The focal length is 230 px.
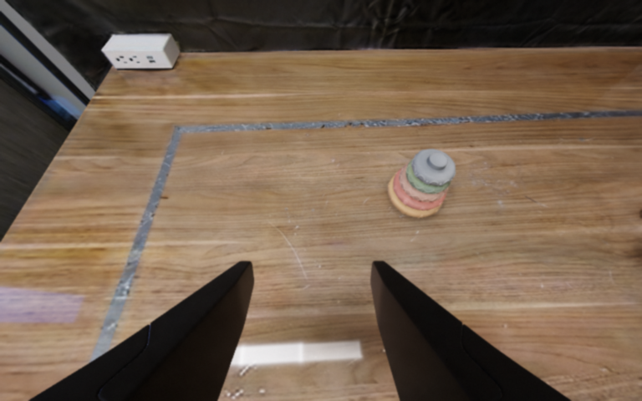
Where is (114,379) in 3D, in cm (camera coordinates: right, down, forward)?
(-3.4, 3.0, 3.8)

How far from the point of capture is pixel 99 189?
0.412 metres

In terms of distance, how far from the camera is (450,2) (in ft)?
1.733

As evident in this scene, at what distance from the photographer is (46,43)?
1.200 metres

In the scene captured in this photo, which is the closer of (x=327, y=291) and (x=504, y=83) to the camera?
(x=327, y=291)

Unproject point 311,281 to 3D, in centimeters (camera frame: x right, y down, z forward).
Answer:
(-1.4, 11.9, 34.1)

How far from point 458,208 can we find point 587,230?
0.672 feet

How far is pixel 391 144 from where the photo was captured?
1.524 ft

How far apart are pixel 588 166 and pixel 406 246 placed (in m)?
0.403

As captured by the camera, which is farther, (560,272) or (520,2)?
(520,2)

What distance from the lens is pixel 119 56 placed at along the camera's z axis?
538mm

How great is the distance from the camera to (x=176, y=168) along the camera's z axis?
434mm

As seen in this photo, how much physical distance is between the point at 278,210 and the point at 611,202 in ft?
1.899

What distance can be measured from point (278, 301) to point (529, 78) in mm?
754

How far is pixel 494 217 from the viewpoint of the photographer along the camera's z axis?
39.1cm

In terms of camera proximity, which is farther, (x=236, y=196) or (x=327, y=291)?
(x=236, y=196)

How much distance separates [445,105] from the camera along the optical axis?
51.7 cm
